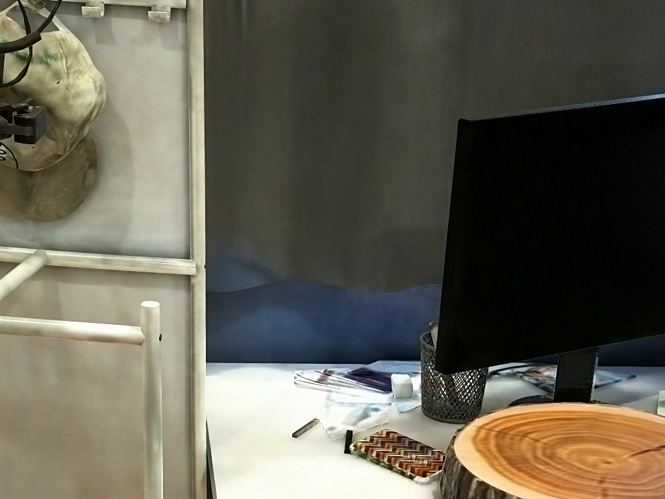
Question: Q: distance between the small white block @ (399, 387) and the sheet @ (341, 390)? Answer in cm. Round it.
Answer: 8

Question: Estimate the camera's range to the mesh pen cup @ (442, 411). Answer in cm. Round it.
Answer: 237

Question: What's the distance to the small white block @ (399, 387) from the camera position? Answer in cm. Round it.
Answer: 243

